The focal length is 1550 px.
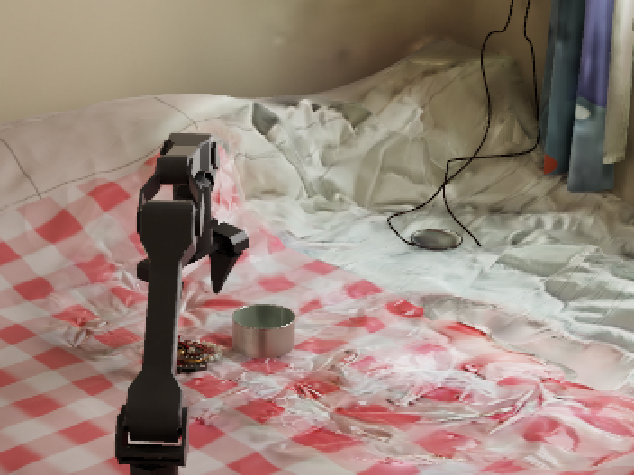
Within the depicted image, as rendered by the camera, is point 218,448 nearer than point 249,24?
Yes

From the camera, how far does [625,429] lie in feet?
6.99

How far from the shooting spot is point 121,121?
9.722 feet

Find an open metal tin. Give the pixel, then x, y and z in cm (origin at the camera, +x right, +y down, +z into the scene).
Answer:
[267, 335], at (-7.6, 15.1, 238.7)

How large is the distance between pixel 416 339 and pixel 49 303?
0.61 meters

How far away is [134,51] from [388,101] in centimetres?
54.4

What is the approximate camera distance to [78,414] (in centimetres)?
221.0

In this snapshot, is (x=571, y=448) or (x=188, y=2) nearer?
(x=571, y=448)

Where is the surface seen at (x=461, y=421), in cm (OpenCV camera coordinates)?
(20.7, 26.3, 221.8)

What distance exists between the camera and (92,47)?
320.8cm

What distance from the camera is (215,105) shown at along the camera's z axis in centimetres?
295.5

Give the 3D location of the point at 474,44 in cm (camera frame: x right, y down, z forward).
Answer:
(34.1, -42.0, 337.4)

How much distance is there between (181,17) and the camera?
3.27 m

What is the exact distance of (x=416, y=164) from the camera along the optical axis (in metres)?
3.12

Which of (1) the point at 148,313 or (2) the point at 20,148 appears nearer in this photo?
(1) the point at 148,313

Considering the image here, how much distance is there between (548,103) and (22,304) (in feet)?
3.73

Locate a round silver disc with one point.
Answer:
(433,243)

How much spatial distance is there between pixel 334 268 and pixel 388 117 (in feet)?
1.81

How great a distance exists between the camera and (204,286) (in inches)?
104.79
